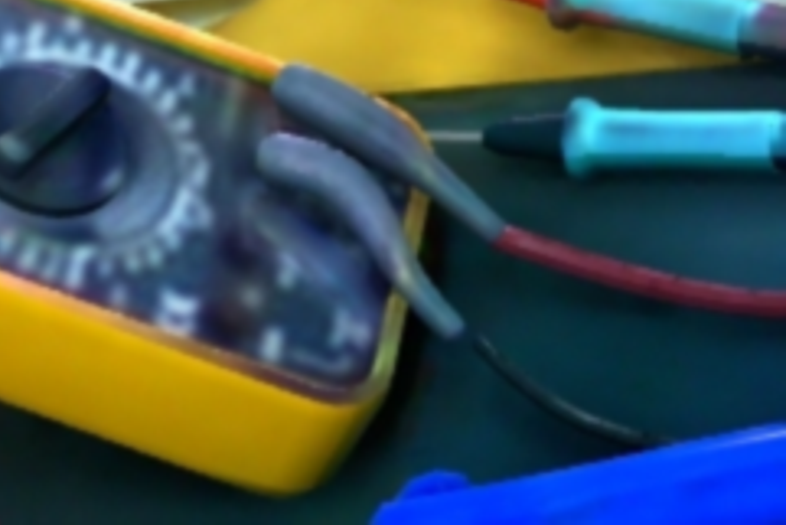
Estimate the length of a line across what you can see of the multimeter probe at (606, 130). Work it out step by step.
Real size ≈ 1.3 cm
Endpoints: (606, 107), (606, 169)
Size in pixels = 169 − 107 = 62 px
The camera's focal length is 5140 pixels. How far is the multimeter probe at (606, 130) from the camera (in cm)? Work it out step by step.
Distance from the camera = focal length × real size / size in pixels = 5140 × 1.3 / 62 = 107.8 cm
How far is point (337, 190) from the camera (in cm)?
100.8
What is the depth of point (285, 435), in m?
1.00
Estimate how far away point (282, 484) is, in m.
1.01
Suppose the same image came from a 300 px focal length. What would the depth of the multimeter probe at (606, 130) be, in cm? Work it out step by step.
Distance from the camera = focal length × real size / size in pixels = 300 × 1.3 / 62 = 6.3 cm
